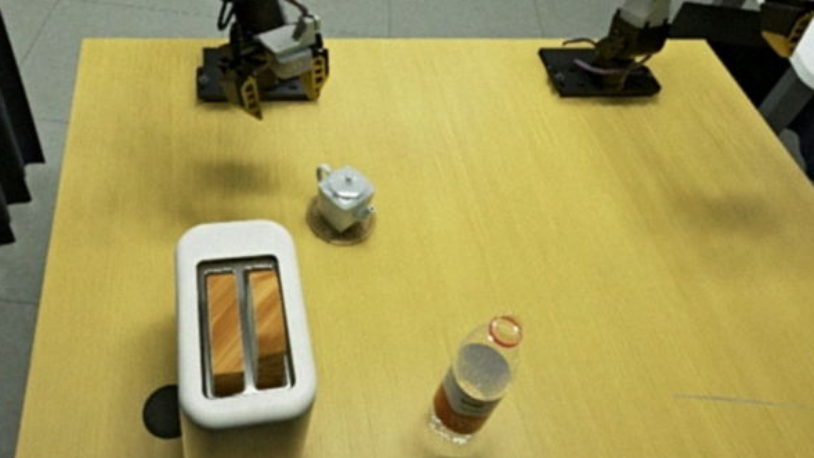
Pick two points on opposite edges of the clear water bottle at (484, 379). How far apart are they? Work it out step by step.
Actual size ≈ 6.2 cm
Edges: (450, 362), (506, 391)
Apparent size = √((506 − 450)² + (391 − 362)²) = 63 px
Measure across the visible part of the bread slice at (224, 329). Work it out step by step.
Actual size ≈ 10.8 cm
Edges: (221, 275), (229, 394)
Apparent size = √((229 − 221)² + (394 − 275)²) = 119 px
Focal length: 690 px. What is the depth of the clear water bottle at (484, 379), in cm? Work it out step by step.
Depth = focal length × actual size / apparent size = 690 × 6.2 / 63 = 67.9 cm
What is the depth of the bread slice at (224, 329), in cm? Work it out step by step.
Depth = focal length × actual size / apparent size = 690 × 10.8 / 119 = 62.6 cm
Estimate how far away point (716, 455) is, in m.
0.804
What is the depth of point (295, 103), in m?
1.132
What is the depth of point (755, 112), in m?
1.255
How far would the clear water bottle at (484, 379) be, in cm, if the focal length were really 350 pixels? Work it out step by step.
Depth = focal length × actual size / apparent size = 350 × 6.2 / 63 = 34.4 cm
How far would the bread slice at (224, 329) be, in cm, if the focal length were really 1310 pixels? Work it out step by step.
Depth = focal length × actual size / apparent size = 1310 × 10.8 / 119 = 118.9 cm
